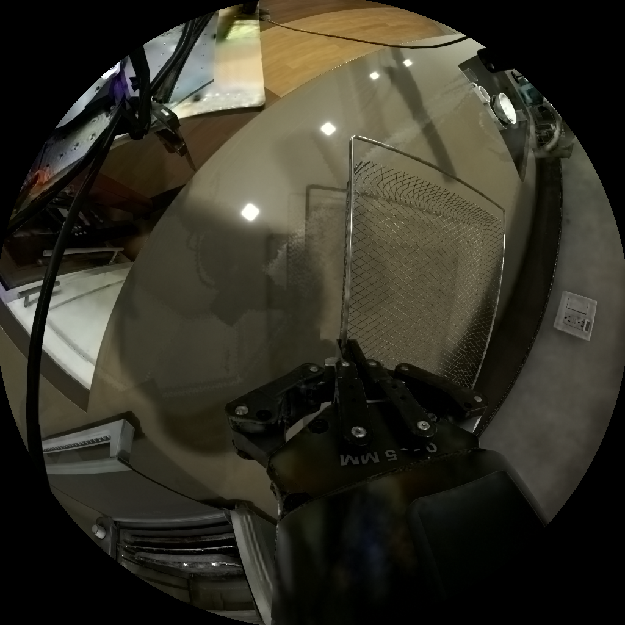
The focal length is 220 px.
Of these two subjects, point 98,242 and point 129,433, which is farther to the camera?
point 98,242

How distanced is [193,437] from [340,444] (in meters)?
0.255

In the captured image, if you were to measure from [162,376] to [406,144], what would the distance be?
407 millimetres

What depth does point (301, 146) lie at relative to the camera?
17.6 centimetres

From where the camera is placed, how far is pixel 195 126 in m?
0.730

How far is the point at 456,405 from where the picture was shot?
0.268 ft

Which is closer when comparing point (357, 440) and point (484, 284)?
point (357, 440)

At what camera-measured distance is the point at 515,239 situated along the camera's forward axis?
35.9cm

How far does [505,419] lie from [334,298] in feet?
1.524

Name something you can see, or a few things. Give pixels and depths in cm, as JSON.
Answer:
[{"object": "frying basket", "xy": [349, 213], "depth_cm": 12.3}]

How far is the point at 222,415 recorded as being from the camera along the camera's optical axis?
226mm

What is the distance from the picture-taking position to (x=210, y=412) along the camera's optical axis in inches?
8.68

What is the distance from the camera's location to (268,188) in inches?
7.08

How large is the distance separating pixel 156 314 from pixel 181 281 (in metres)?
0.042

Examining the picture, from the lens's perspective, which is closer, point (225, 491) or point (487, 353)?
point (225, 491)

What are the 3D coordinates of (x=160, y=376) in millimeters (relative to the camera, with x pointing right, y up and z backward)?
(-165, -69, -190)

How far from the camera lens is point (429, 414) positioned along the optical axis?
8.0 cm

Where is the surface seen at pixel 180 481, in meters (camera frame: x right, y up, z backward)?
(-0.214, -0.274, -0.232)
